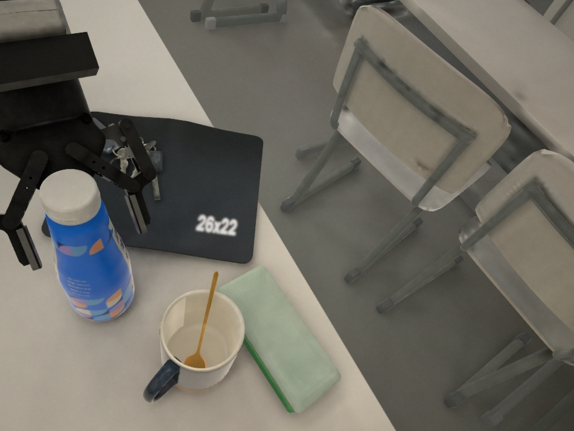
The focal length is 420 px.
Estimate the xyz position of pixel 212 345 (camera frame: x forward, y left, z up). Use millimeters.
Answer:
(478, 86, -149)

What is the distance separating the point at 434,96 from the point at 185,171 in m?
0.592

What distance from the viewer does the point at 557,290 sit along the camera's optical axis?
91.6cm

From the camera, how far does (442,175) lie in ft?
3.335

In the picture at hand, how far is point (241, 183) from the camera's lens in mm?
611

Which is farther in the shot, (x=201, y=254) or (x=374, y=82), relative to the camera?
(x=374, y=82)

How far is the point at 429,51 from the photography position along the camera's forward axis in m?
0.863

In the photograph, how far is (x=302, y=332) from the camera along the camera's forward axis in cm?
48.0

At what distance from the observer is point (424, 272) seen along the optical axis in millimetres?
1326

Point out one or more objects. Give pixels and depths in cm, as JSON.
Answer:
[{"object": "blue drink bottle", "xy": [90, 284], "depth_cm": 38.3}, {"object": "chair", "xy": [426, 160], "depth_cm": 103.5}, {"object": "gold spoon", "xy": [194, 362], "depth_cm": 44.8}, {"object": "green sponge", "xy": [272, 351], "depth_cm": 46.1}]

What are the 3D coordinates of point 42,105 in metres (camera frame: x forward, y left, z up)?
(0.322, 0.189, 0.084)

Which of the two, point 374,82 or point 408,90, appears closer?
point 408,90

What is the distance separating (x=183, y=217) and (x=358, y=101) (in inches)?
27.68

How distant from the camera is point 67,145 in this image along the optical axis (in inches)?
13.70

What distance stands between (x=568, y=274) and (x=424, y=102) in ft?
1.533

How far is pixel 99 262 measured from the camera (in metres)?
0.368

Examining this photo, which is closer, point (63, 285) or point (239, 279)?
point (63, 285)

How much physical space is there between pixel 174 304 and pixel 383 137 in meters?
0.833
